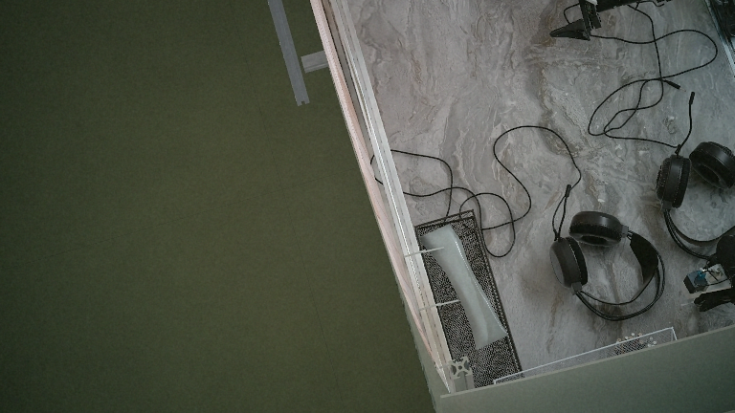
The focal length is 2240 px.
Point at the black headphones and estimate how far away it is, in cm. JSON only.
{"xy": [719, 175], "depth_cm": 431.6}
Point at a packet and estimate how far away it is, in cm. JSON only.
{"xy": [482, 330], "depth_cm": 394.8}
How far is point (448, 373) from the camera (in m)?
3.913
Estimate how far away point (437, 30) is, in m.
4.571
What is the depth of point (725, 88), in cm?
446.9
